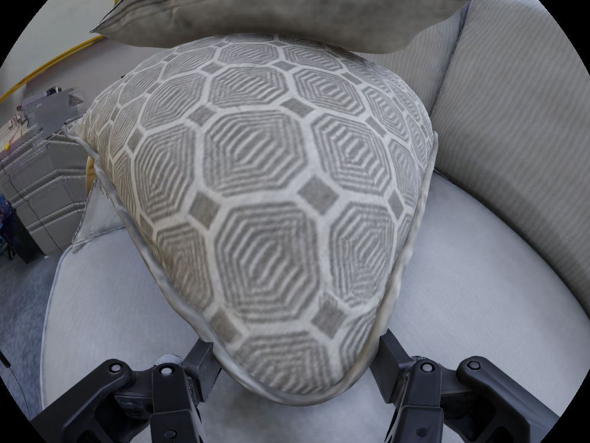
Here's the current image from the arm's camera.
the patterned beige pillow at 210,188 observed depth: 3.3 in
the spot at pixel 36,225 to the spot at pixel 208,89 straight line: 49.5 in
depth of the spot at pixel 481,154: 10.4 in
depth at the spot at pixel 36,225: 22.2 in
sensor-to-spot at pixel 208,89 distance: 4.0 in
